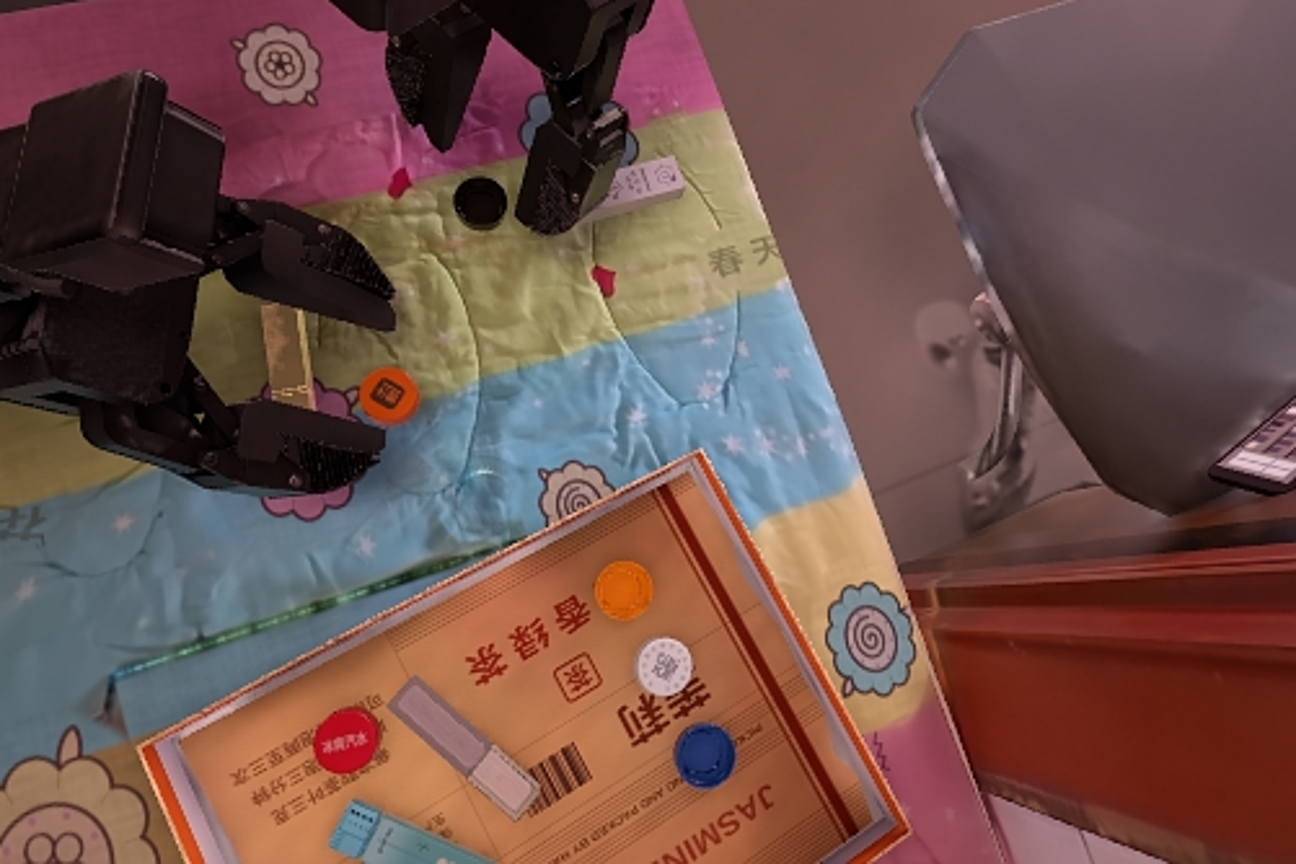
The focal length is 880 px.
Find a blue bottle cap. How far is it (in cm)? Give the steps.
Pixel: (707, 759)
Edges: (681, 732), (728, 778)
Span in pixels = √((728 - 681)² + (778 - 732)²) = 66 px
Physical span ≈ 3.5 cm
Distance from the camera = focal length × physical span / span in pixels = 880 × 3.5 / 66 = 46.7 cm
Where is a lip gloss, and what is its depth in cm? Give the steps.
Pixel: (453, 748)
Edges: (400, 690), (479, 760)
Span in pixels = √((479 - 400)² + (760 - 690)²) = 106 px
Physical span ≈ 5.2 cm
Distance from the camera = focal length × physical span / span in pixels = 880 × 5.2 / 106 = 43.2 cm
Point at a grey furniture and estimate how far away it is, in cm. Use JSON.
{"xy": [1170, 265], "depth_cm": 75.0}
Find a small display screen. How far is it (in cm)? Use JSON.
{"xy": [1274, 456], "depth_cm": 65.2}
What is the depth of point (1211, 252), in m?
0.759
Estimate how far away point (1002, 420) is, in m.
1.036
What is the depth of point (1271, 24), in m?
0.838
